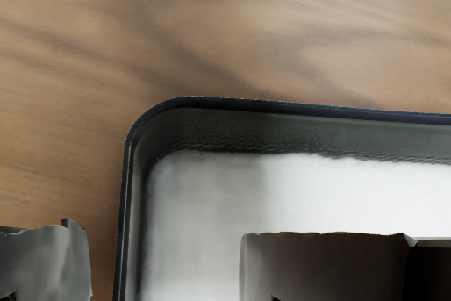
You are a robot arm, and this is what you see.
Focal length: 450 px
Say how far the tool tip is from the point at (93, 253). -> The gap is 83 mm.
Does the direction the gripper faces take it within 39 mm of the point at (359, 216)? Write 1 for yes and 0 for no. -> 0
how far do I still have to push forward to be even with the point at (359, 216) -> Looks like 75 mm.
